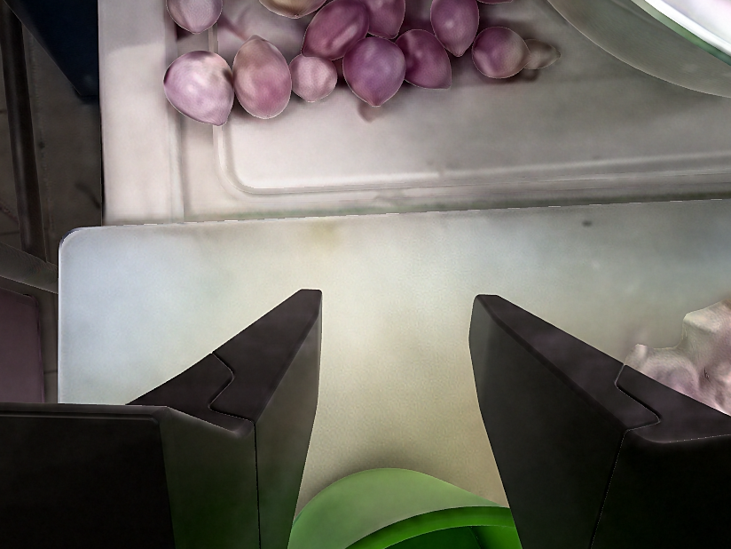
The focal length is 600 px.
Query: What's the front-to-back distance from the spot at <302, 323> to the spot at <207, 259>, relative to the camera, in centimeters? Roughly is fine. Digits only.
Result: 14
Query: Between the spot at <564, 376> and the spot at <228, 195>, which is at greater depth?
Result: spot at <228, 195>
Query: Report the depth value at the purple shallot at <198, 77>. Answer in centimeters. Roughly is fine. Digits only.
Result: 23
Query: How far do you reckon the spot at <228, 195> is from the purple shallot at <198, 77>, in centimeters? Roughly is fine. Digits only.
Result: 5
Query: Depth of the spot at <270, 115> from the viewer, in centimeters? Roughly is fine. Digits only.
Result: 24
